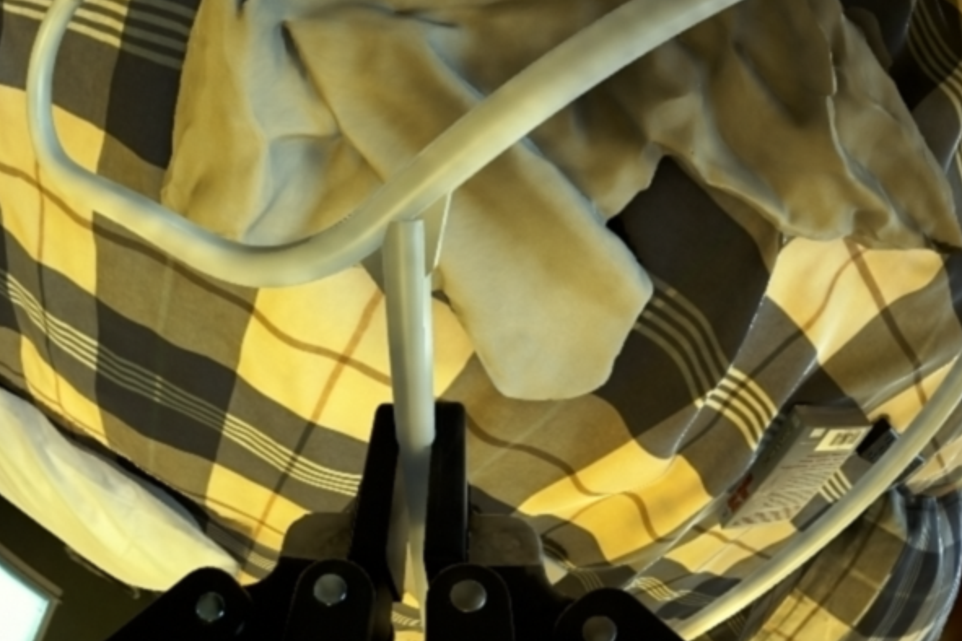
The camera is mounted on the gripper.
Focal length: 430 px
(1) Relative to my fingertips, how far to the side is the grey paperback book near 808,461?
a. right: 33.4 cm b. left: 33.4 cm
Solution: a
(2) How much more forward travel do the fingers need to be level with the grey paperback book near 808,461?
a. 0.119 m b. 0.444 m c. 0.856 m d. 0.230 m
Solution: a
